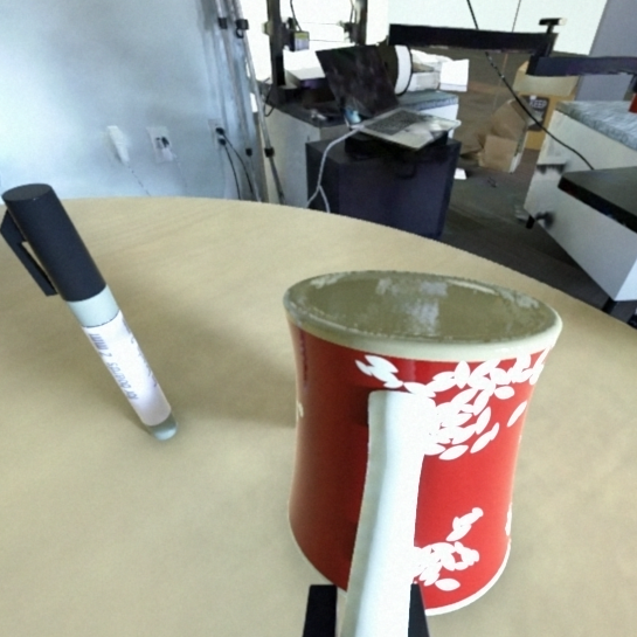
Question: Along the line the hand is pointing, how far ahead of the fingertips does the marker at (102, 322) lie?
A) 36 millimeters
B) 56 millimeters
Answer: B

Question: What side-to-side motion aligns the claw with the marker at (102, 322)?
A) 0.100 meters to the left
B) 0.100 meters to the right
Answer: A

